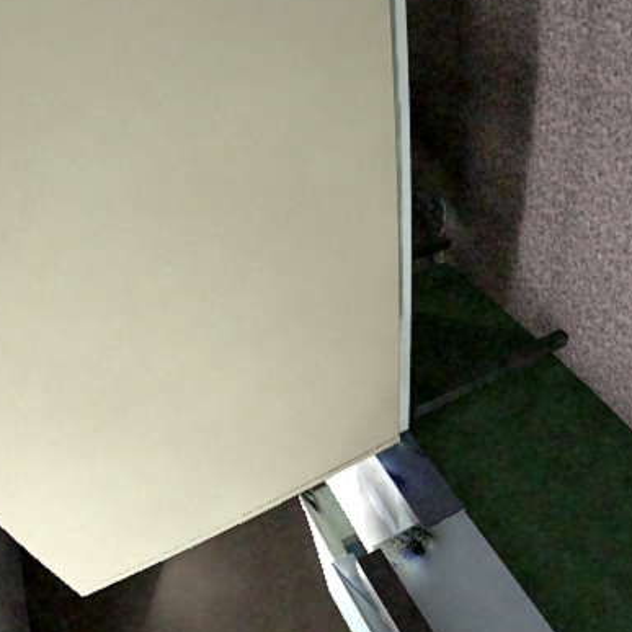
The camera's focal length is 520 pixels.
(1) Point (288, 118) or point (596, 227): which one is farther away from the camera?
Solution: point (596, 227)
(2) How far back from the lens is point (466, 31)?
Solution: 139.2 cm
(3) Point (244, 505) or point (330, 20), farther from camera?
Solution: point (244, 505)
